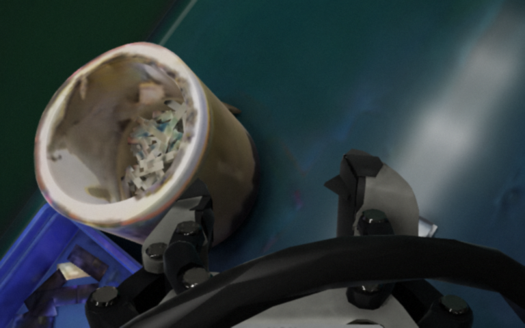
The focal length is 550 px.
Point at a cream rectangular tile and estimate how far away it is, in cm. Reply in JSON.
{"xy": [76, 268], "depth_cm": 37.6}
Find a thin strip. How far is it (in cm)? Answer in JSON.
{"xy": [137, 180], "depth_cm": 36.8}
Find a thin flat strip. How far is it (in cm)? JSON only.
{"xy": [156, 130], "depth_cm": 36.0}
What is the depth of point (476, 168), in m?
0.33
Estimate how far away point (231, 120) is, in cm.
33.4
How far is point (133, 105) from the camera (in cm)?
35.7
